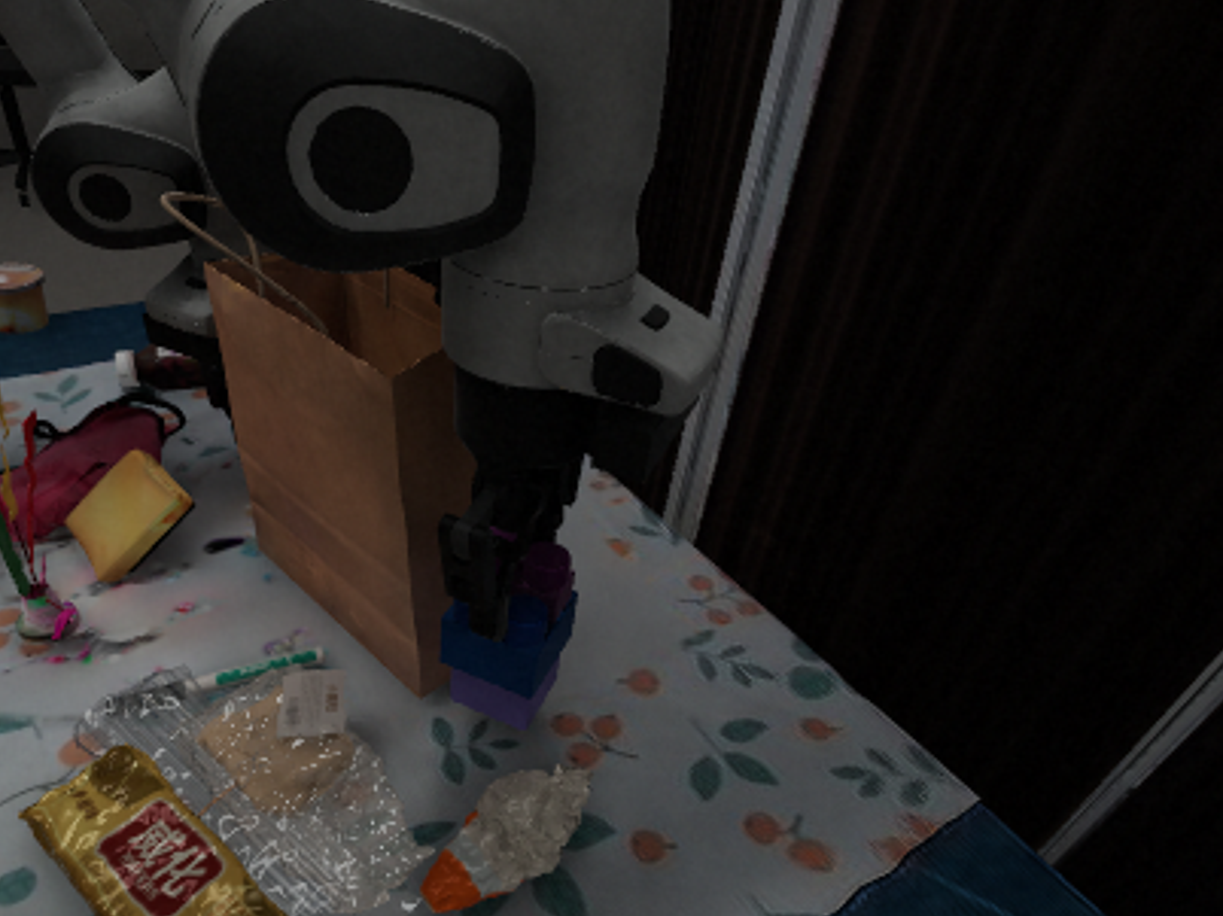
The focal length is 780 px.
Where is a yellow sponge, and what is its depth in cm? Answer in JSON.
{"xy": [138, 527], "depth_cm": 61.8}
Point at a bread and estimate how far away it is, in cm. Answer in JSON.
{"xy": [278, 741], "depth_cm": 47.3}
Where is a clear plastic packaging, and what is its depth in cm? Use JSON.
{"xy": [150, 722], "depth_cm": 49.5}
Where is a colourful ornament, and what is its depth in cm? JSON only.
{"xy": [47, 625], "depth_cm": 57.3}
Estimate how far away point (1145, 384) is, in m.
0.63
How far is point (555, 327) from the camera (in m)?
0.32
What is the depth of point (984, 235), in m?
0.65
